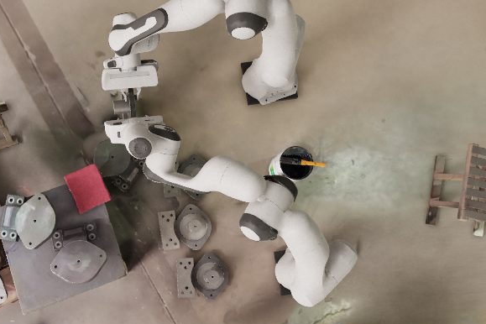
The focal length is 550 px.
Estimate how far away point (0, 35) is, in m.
2.171
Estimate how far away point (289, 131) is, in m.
2.211
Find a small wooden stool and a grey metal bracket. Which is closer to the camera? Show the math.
Small wooden stool: pixel (468, 183), depth: about 197.8 cm
Grey metal bracket: pixel (79, 266), depth: about 170.2 cm
Depths: 170.2 < 197.8
Answer: grey metal bracket
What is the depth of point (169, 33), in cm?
222.1
